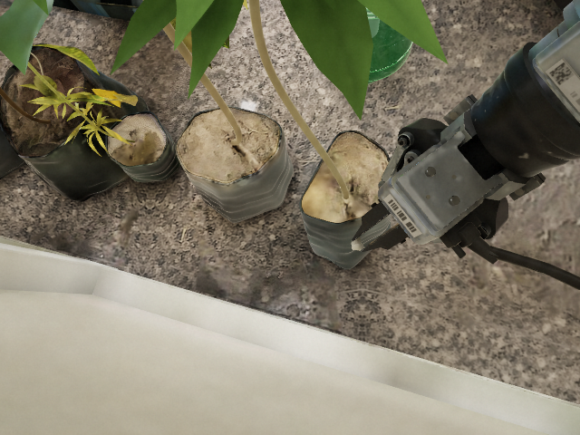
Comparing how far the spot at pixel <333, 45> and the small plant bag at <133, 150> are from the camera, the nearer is the spot at pixel <333, 45>.
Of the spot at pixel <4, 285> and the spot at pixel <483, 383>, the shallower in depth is the spot at pixel <4, 285>.
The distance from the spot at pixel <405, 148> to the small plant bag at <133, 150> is 34.3 cm.
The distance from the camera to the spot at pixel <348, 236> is 44.9 cm.
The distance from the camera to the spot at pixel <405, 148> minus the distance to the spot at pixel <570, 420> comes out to -14.1 cm.
